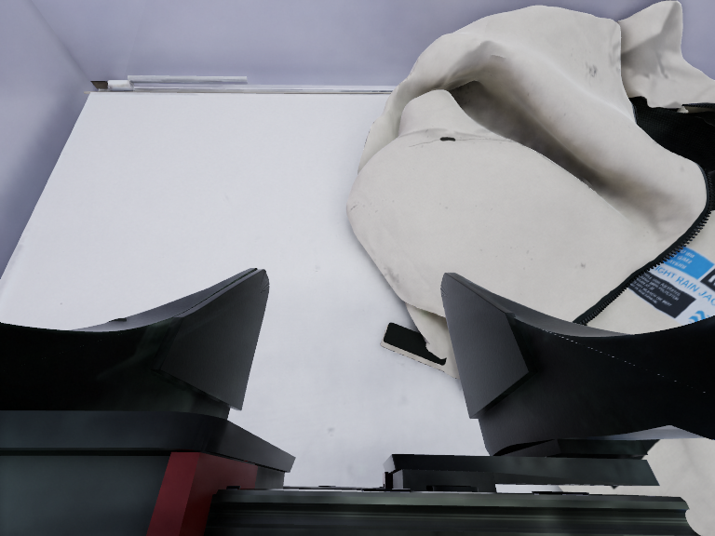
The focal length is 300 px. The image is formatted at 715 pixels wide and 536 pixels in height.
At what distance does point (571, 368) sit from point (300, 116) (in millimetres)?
431

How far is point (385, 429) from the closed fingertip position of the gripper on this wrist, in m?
0.163

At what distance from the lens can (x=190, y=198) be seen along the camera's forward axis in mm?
333

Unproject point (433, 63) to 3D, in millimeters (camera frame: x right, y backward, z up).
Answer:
(84, -332, 226)

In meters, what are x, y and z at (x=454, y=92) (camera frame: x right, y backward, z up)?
(0.135, -0.418, 0.244)

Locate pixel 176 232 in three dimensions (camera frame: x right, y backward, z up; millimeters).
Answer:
(-188, -312, 37)

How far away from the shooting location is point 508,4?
394 mm

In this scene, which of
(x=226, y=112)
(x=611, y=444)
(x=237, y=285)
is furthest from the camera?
(x=226, y=112)

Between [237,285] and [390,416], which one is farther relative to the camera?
[390,416]

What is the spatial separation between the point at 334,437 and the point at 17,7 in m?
0.553

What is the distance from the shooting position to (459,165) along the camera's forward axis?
0.299 metres

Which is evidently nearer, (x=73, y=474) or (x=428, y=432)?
(x=73, y=474)

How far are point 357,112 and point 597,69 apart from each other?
30.9 centimetres

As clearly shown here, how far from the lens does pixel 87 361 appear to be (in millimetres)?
59

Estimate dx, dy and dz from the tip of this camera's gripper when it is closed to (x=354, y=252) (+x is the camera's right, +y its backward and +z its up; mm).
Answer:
(-2, -170, 16)

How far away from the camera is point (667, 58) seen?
428 millimetres

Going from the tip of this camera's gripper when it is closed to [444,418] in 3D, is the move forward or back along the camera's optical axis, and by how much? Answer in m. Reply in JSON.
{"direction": "forward", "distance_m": 0.102}

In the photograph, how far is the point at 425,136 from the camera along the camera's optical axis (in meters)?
0.305

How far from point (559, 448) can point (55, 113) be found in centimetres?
56.2

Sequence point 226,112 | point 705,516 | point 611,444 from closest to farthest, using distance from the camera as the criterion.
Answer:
point 611,444 → point 705,516 → point 226,112

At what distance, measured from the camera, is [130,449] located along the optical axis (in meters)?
0.029

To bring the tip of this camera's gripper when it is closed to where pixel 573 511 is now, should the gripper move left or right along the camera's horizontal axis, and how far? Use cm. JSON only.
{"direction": "right", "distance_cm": 2.4}

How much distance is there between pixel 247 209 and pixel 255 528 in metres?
0.334

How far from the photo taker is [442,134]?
0.305 meters

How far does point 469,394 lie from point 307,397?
0.166m

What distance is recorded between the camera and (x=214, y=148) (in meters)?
0.371
